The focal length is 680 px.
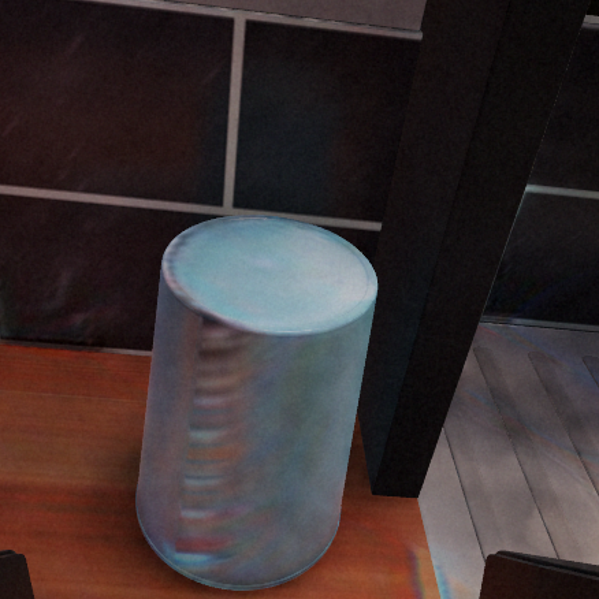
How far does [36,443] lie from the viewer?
0.538 feet

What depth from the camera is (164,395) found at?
0.123 m

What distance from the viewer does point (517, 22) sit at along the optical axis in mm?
103

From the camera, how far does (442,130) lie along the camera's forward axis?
0.129 m

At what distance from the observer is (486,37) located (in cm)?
11.0

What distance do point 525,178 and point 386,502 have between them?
0.085 metres

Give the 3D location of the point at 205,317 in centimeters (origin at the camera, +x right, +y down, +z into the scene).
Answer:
(-1.5, 0.3, 10.8)

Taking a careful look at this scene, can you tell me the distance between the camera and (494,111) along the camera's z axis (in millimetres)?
110

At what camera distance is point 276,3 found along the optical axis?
142mm

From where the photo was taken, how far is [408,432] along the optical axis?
15.3 centimetres

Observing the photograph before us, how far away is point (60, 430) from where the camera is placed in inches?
6.63

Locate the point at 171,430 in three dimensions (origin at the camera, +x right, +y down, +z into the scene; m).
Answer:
(-0.024, 0.024, 0.124)

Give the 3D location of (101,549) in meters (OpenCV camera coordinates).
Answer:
(-0.042, 0.053, 0.144)
